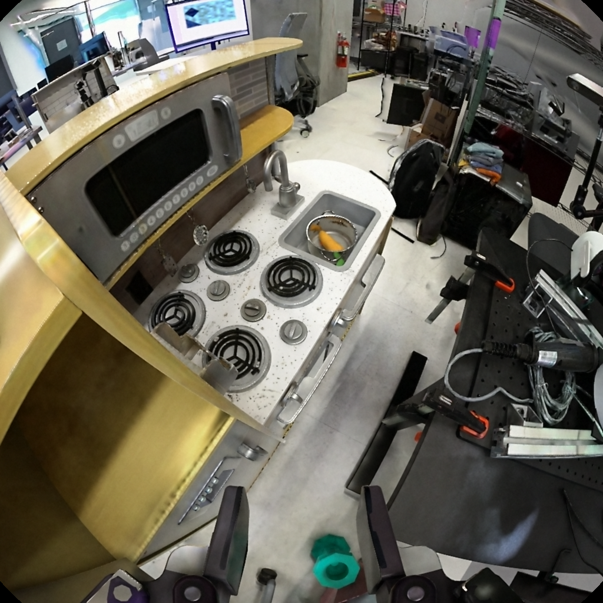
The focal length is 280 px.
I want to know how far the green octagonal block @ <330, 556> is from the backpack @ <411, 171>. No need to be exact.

They're about 165 cm apart.

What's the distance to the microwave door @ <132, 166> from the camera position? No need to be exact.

28 cm or so.

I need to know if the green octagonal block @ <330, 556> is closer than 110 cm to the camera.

yes

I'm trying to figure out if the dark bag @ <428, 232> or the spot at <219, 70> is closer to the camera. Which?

The spot at <219, 70> sits closer.

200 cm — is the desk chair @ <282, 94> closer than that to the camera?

yes

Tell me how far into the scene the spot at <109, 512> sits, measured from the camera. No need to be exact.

The camera is 22 cm from the spot at <109, 512>.

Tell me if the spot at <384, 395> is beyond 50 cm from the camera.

yes

